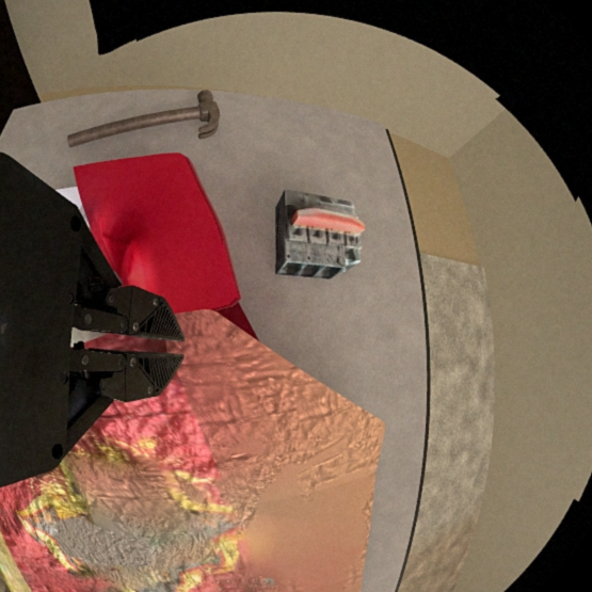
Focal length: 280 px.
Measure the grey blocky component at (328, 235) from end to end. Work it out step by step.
Actual size: about 11.2 cm
Edge pixels: (275, 231), (361, 239)
Apparent size = sqrt((361 - 275)^2 + (239 - 231)^2) = 86 px
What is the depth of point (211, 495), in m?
0.244
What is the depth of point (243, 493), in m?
0.252
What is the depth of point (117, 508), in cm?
22.4
